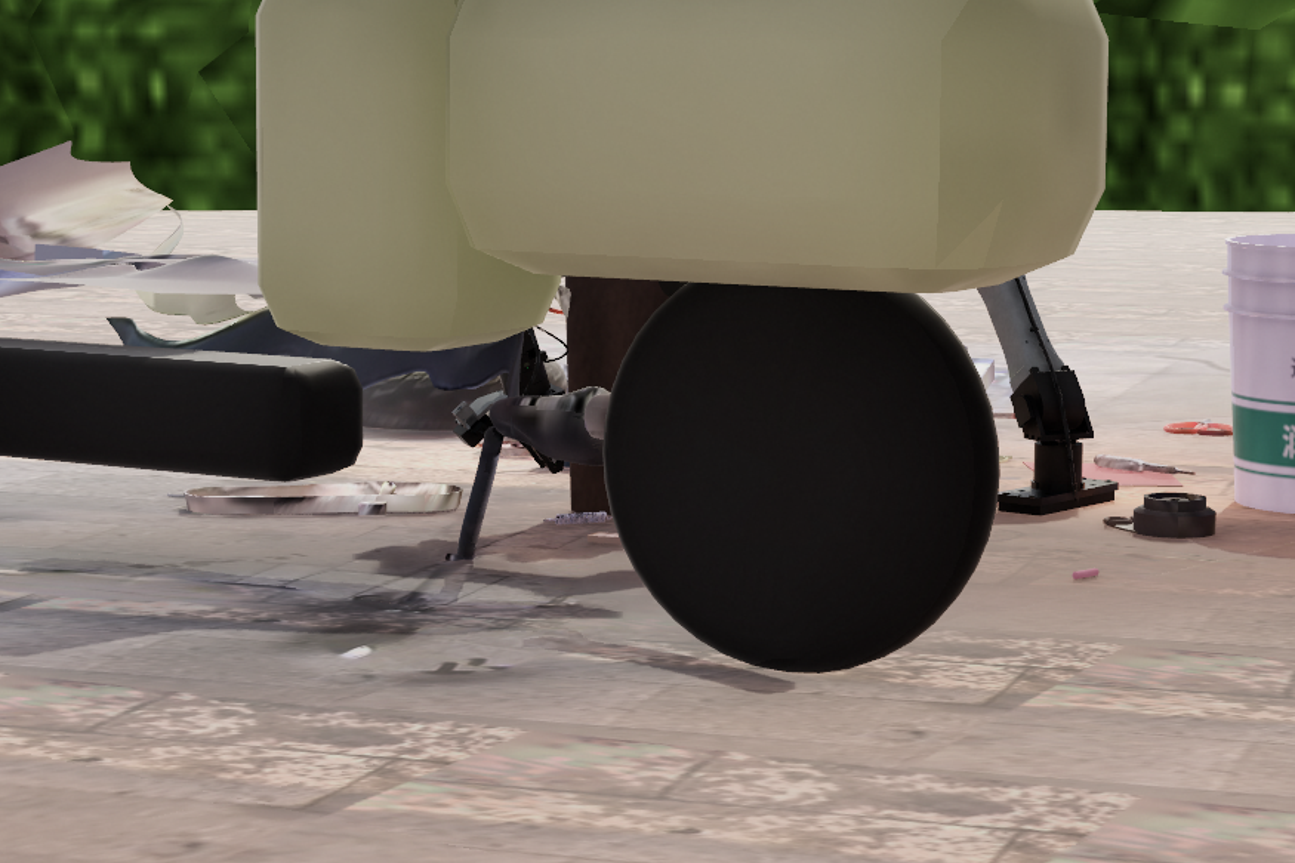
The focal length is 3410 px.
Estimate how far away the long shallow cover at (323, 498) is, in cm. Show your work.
Real size ≈ 35.2 cm
Edge pixels: (185, 498), (461, 498)
Size in pixels = 461 − 185 = 276 px
Distance from the camera = focal length × real size ÷ size in pixels = 3410 × 35.2 ÷ 276 = 434.9 cm
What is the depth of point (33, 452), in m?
3.676
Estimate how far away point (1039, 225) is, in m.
3.092
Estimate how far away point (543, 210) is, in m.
3.223
